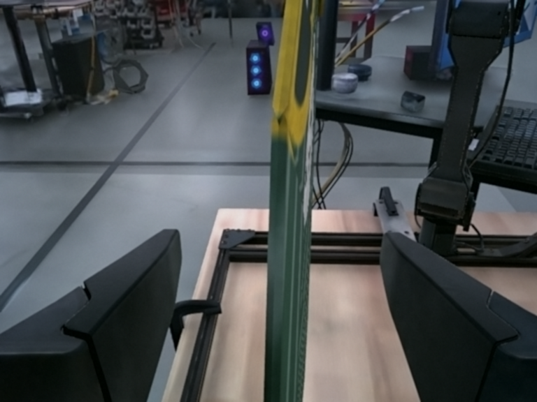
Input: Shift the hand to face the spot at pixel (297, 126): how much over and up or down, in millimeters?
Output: right by 6 / up by 22
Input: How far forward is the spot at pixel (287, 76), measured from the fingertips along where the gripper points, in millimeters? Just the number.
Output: 21
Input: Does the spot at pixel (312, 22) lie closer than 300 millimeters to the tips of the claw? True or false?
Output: true
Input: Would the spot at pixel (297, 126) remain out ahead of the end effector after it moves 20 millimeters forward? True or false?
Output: true
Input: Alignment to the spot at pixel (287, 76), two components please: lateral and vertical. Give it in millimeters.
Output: right by 1 / up by 42
